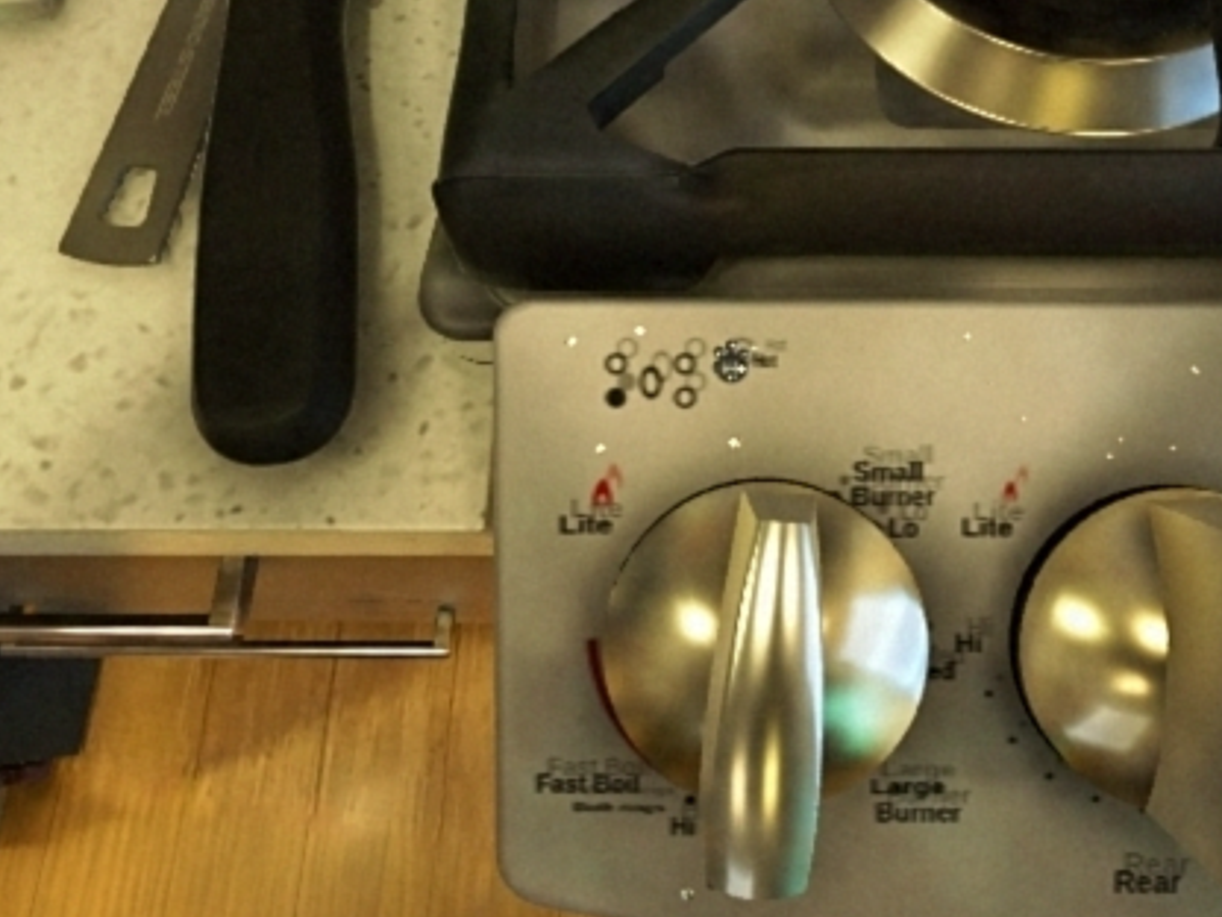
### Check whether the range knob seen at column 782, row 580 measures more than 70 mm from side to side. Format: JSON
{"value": false}

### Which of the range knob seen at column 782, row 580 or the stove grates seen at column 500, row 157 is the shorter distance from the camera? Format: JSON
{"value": "range knob"}

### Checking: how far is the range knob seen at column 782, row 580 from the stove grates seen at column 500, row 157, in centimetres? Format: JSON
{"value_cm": 8.4}

